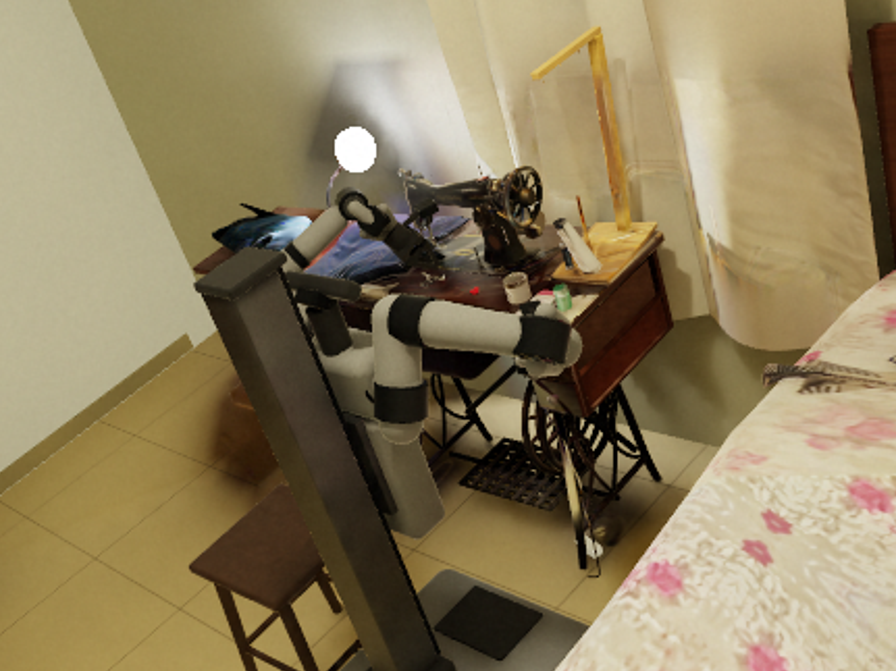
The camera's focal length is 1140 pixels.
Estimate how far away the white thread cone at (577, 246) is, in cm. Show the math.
Physical size: about 14.2 cm
Opposite edges: (561, 218), (594, 273)
Size in the image = sqrt((594 - 561)^2 + (273 - 218)^2) = 64 px
Depth = focal length * physical size / size in the image = 1140 * 14.2 / 64 = 252.9 cm
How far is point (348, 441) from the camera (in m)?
2.059
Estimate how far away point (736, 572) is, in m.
1.674
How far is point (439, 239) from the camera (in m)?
2.870
